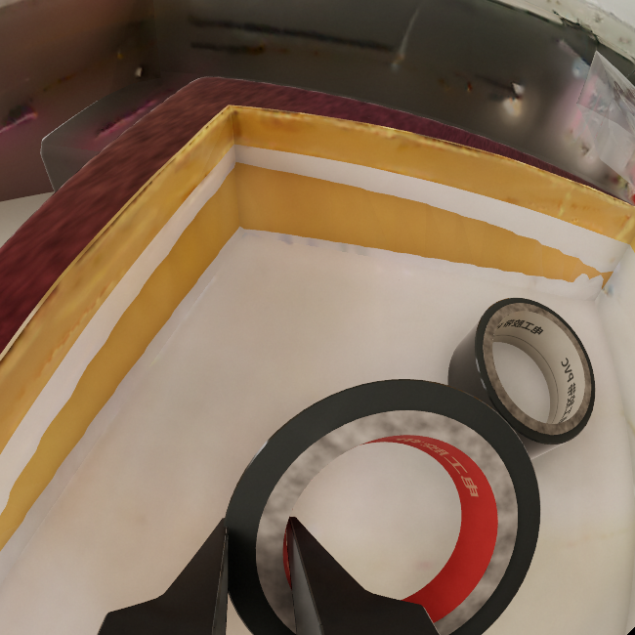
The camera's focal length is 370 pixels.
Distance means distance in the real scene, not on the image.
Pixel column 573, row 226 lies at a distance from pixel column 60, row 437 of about 22.4 centimeters.
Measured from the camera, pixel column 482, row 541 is 6.1 centimeters away.
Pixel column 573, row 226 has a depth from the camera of 14.7 centimeters.
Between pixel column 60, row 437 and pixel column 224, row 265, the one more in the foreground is pixel column 60, row 437.
